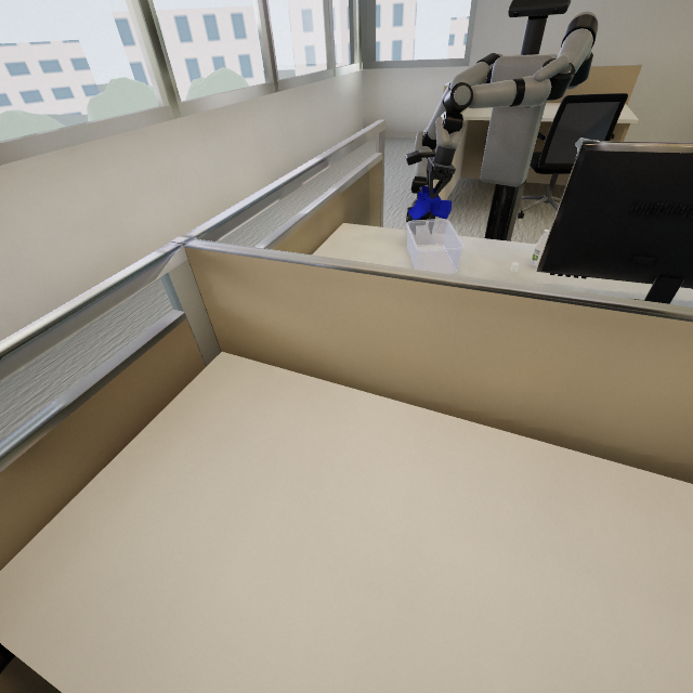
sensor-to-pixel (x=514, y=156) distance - 1.40 metres
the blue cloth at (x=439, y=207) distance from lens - 1.20 metres
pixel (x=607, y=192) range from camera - 0.78 metres
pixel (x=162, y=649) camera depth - 0.49 metres
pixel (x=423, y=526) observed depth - 0.60 metres
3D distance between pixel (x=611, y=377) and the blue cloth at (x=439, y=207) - 0.78 metres
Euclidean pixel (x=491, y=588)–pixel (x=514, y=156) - 1.45 metres
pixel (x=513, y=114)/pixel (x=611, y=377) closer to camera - pixel (x=611, y=377)
